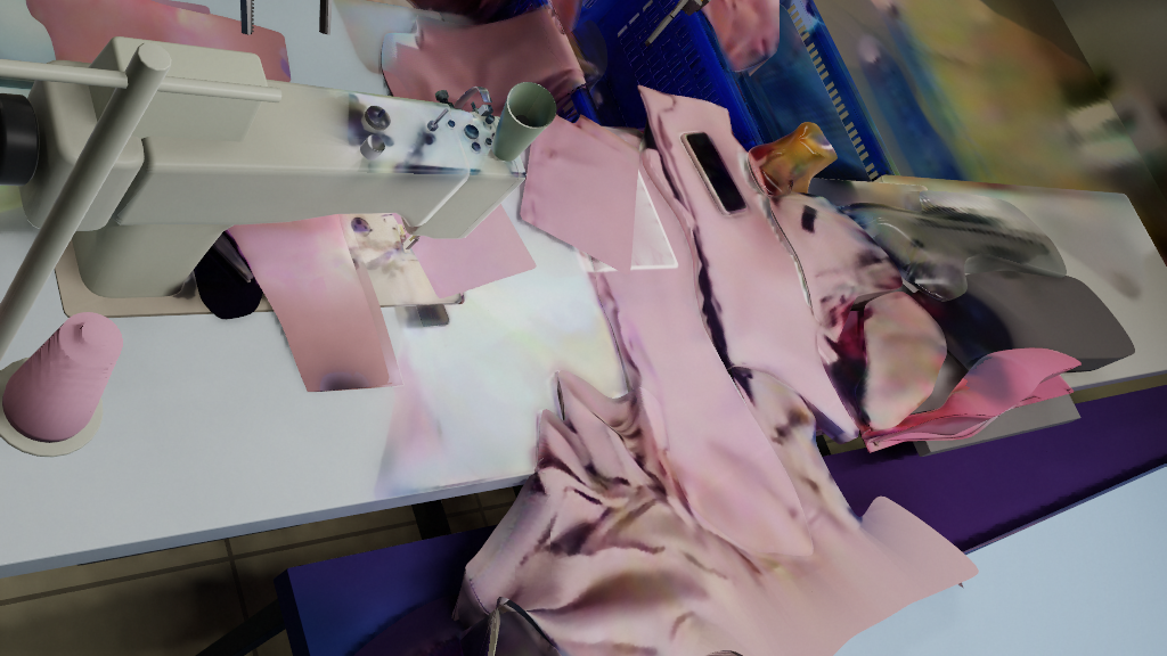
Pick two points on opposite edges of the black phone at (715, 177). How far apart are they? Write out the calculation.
Physical size ≈ 15.3 cm
Edge pixels: (691, 132), (736, 214)
Size in the image = √((736 − 691)² + (214 − 132)²) = 94 px
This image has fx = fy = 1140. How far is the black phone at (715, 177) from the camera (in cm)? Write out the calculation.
Distance = focal length × physical size ÷ size in the image = 1140 × 15.3 ÷ 94 = 185.6 cm
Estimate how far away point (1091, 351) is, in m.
2.281
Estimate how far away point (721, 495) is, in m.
1.480
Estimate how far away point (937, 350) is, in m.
1.916
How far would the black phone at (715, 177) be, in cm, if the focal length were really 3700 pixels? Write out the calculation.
Distance = focal length × physical size ÷ size in the image = 3700 × 15.3 ÷ 94 = 602.2 cm
